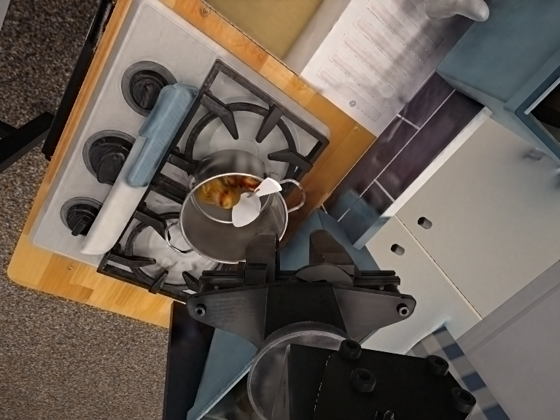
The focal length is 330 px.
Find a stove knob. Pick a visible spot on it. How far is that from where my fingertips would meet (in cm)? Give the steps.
Where the fingertips would meet: at (293, 250), depth ~ 21.0 cm
Stove knob: at (150, 80), depth ~ 28.0 cm
Forward = object depth - fingertip depth = 28.0 - 21.0 = 7.0 cm
Right of the fingertips ~ -11.9 cm
Down from the fingertips ~ -13.6 cm
Distance = sqrt(forward**2 + right**2 + down**2) = sqrt(7.0**2 + (-11.9)**2 + (-13.6)**2) = 19.4 cm
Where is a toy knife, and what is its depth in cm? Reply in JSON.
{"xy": [167, 109], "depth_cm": 28.5}
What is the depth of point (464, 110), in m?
0.281
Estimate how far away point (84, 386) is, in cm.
133.6
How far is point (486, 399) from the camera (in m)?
0.171
